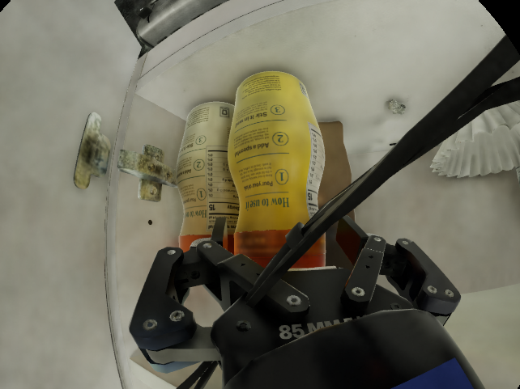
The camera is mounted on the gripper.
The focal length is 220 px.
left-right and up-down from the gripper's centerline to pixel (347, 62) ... 60 millimeters right, 138 millimeters up.
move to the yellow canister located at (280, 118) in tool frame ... 3 millimeters left, 78 millimeters up, 8 millimeters forward.
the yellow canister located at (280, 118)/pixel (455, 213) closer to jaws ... The yellow canister located at (280, 118).
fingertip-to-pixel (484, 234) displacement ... 371 millimeters right, 37 millimeters down, 23 millimeters forward.
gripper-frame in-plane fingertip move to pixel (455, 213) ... 317 millimeters right, 18 millimeters down.
